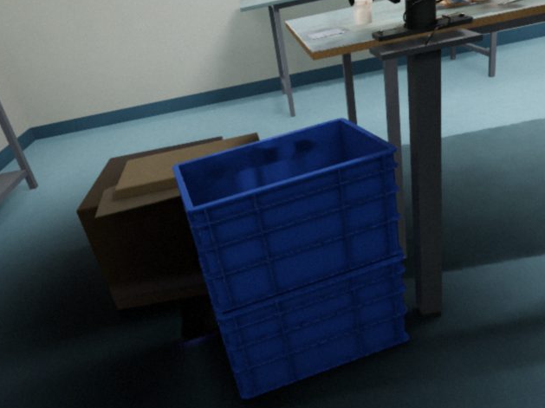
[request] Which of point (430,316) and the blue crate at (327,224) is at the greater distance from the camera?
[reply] point (430,316)
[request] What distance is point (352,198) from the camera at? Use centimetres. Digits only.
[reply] 109.2
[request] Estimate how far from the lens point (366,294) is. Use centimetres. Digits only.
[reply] 120.5
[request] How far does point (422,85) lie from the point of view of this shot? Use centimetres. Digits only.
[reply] 106.1
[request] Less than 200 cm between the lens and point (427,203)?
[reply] yes
